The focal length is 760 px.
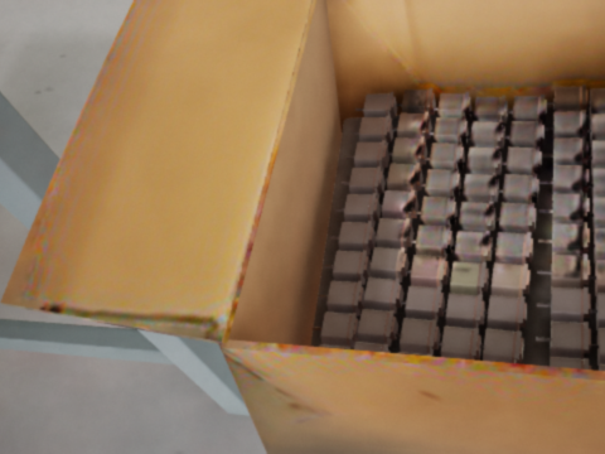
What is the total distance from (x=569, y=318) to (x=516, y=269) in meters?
0.038

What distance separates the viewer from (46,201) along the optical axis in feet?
1.217

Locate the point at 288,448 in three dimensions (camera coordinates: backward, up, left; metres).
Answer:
(-0.398, -0.116, 0.008)

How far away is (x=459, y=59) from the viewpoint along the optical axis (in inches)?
18.15

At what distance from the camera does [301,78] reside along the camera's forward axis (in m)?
0.402

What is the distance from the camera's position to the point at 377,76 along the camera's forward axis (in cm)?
48.7

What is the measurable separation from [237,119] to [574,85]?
219 millimetres

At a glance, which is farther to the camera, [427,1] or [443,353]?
[427,1]

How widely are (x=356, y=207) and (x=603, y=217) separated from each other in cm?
13.9

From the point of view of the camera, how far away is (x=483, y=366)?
293mm

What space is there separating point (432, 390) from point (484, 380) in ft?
0.082

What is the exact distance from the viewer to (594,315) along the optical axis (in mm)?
396

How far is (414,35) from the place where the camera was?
17.77 inches

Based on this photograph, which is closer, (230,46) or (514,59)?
(230,46)

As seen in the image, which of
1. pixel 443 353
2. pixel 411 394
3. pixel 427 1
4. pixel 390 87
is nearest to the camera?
pixel 411 394

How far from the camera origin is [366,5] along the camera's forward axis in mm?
439

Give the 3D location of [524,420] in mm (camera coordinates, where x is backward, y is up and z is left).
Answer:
(-320, -83, -95)

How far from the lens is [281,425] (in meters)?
0.375

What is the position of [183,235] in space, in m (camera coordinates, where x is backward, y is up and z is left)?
(-0.351, -0.004, 0.055)

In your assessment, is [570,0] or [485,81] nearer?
[570,0]

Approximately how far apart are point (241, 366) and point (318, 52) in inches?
7.66

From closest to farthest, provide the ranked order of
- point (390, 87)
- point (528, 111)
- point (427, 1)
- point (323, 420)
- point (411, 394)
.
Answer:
point (411, 394), point (323, 420), point (427, 1), point (528, 111), point (390, 87)

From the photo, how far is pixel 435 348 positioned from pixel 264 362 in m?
0.118
